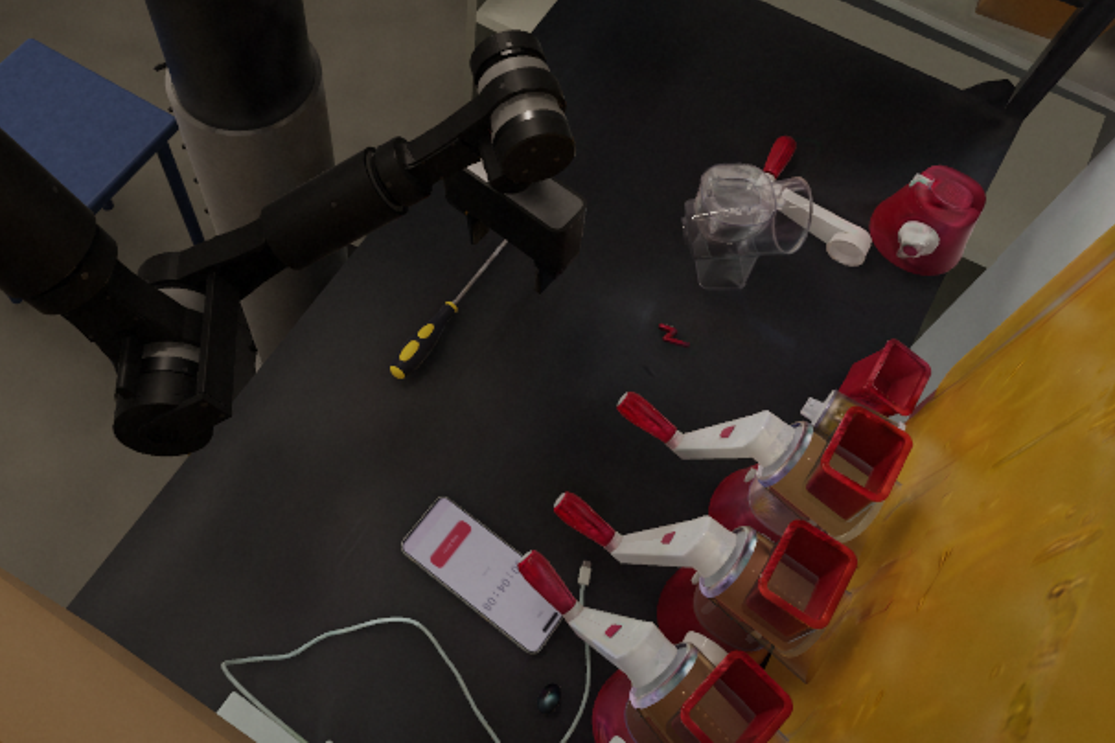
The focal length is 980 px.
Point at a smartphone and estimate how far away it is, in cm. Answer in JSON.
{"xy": [475, 583], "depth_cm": 95.1}
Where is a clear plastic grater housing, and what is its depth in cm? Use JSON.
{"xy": [753, 223], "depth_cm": 100.5}
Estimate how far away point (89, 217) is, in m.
0.686
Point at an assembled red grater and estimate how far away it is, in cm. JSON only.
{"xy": [643, 674], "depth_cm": 76.0}
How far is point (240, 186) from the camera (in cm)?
118.0
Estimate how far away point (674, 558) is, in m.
0.829
